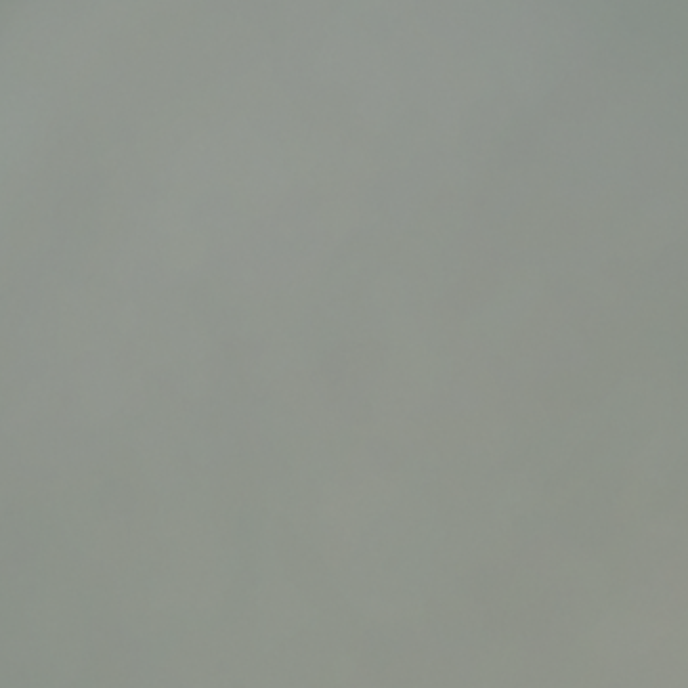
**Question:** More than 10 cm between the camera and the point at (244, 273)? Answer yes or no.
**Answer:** Yes

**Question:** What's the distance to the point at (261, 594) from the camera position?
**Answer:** Its depth is about 32.4 cm.

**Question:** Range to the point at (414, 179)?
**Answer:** Maybe 32.9 cm.

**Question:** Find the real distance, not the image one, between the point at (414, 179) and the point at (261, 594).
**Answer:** Roughly 4.4 cm.

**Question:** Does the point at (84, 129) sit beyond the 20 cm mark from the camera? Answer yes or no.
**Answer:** Yes

